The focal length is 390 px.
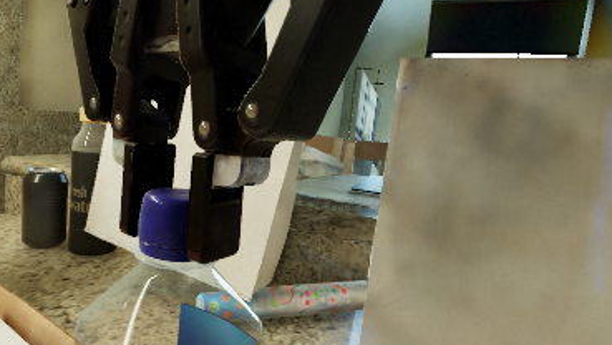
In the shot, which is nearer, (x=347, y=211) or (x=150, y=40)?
(x=150, y=40)

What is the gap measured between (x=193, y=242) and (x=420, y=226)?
108 mm

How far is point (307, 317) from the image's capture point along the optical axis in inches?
18.52

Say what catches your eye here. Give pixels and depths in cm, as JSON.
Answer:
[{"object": "black drink can", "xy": [43, 183], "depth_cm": 52.5}]

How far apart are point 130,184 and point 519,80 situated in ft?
0.522

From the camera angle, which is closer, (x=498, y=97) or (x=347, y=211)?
(x=498, y=97)

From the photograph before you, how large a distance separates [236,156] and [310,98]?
1.13 inches

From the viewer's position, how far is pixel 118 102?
5.40 inches

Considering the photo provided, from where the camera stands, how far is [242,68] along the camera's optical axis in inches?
4.96

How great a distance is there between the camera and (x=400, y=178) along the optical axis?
0.618 feet

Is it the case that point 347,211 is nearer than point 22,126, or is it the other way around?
point 347,211

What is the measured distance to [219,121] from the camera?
4.52 inches

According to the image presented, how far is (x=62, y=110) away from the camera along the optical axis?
32.23 inches

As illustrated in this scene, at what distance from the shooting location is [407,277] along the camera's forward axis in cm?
19.1

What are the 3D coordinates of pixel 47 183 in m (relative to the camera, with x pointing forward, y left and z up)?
(0.527, 0.397, -0.016)

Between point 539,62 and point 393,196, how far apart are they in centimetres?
7.7

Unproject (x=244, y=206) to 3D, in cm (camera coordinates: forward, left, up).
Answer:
(40.6, 7.1, -3.6)

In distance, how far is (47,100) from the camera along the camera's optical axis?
77.6 centimetres
